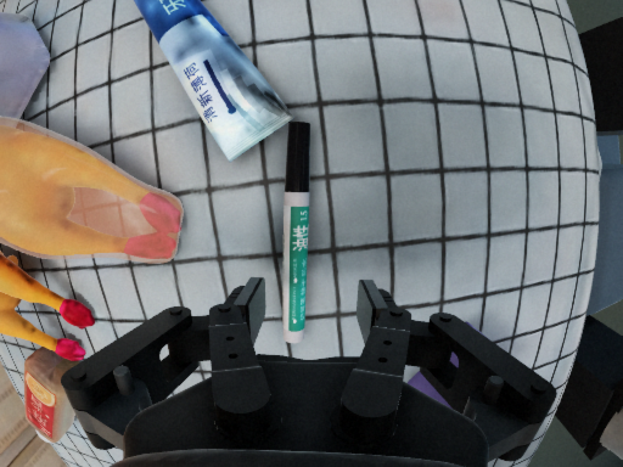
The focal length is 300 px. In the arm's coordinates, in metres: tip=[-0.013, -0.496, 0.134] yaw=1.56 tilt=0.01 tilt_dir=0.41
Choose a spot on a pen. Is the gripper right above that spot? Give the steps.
Pen: at (296, 332)
Spot straight below the gripper: (312, 269)
Offset right in the picture ≈ -0.010 m
Offset up in the picture ≈ -0.040 m
Picture right, in the arm's axes = (cos(yaw), sin(yaw)) = (cos(1.56), sin(1.56)) = (0.011, 1.000)
Picture up, in the arm's axes = (-sin(yaw), cos(yaw)) = (-1.000, 0.011)
Move = offset right · picture right + offset up · picture up = -0.010 · (0.011, 1.000) + (-0.040) · (-1.000, 0.011) = (0.040, -0.010) m
Target = tip + move = (-0.013, -0.496) + (0.040, -0.010) = (0.027, -0.506) m
Distance to move = √(0.040² + (-0.010)²) = 0.041 m
Lined up (within 0.02 m)? 0.041 ≥ 0.02, so no
